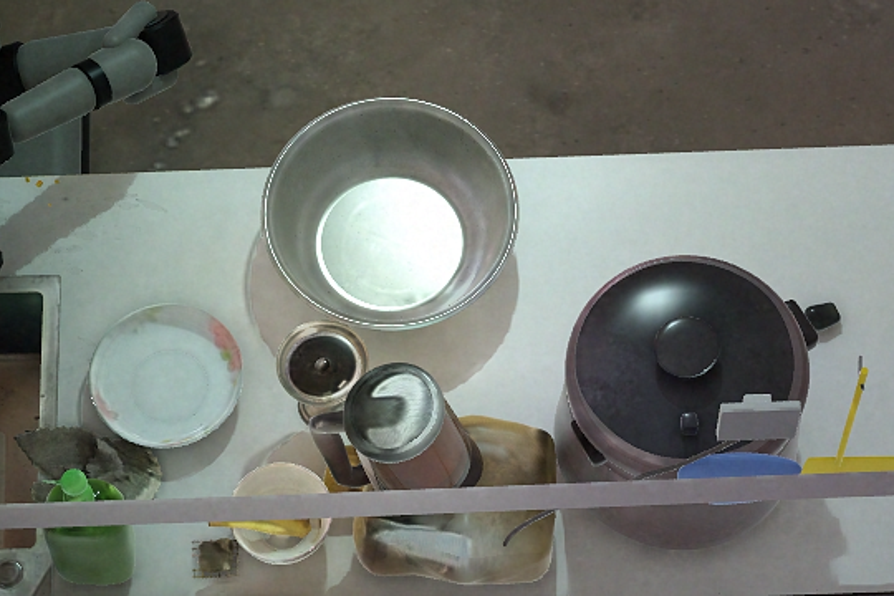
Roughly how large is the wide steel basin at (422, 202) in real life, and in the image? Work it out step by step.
True span: about 33.1 cm
Opposite edges: (259, 213), (519, 213)
Span in pixels = 519 - 259 = 260 px
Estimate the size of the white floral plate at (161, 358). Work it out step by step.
True span: about 19.8 cm
Opposite edges: (87, 375), (242, 375)
Span in pixels = 242 - 87 = 155 px
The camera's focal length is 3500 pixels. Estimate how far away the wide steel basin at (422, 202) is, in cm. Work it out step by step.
Depth = focal length * true span / span in pixels = 3500 * 33.1 / 260 = 445.6 cm
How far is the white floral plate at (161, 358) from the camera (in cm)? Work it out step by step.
Depth = focal length * true span / span in pixels = 3500 * 19.8 / 155 = 447.1 cm
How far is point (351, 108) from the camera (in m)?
4.522
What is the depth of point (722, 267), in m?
4.210
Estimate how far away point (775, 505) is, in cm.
435.4
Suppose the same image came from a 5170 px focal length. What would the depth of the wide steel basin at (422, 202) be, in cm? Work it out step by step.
Depth = focal length * true span / span in pixels = 5170 * 33.1 / 260 = 658.2 cm
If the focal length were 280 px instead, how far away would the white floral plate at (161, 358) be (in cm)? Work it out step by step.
Depth = focal length * true span / span in pixels = 280 * 19.8 / 155 = 35.8 cm
